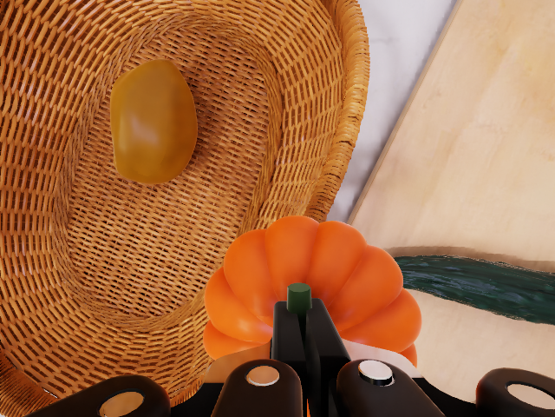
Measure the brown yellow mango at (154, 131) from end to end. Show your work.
Real size: about 8.8 cm
Edges: (148, 60), (159, 184)
Apparent size = sqrt((159 - 148)^2 + (184 - 60)^2) = 124 px
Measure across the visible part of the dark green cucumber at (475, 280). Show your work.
Real size: about 3.3 cm
Edges: (470, 306), (481, 258)
Apparent size = sqrt((481 - 470)^2 + (306 - 258)^2) = 49 px
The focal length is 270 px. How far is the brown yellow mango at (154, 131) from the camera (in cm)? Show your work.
Depth = focal length * real size / apparent size = 270 * 8.8 / 124 = 19.2 cm
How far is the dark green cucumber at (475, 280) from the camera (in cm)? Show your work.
Depth = focal length * real size / apparent size = 270 * 3.3 / 49 = 18.2 cm
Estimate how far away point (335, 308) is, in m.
0.091
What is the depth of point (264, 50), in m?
0.231
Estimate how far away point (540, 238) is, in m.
0.206
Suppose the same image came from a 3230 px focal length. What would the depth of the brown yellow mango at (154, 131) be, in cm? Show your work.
Depth = focal length * real size / apparent size = 3230 * 8.8 / 124 = 229.2 cm
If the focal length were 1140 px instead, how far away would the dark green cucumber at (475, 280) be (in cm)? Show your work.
Depth = focal length * real size / apparent size = 1140 * 3.3 / 49 = 76.8 cm
